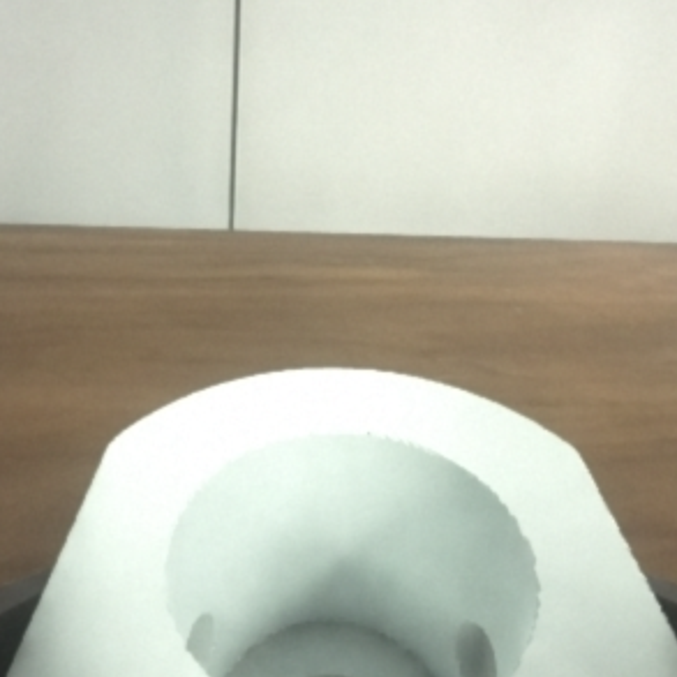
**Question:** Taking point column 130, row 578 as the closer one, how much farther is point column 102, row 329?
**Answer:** It's 21.7 centimetres deeper.

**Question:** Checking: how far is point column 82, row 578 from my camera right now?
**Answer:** 6.6 centimetres, roughly.

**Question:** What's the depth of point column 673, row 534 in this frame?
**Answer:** Point column 673, row 534 sits about 21.8 centimetres away.

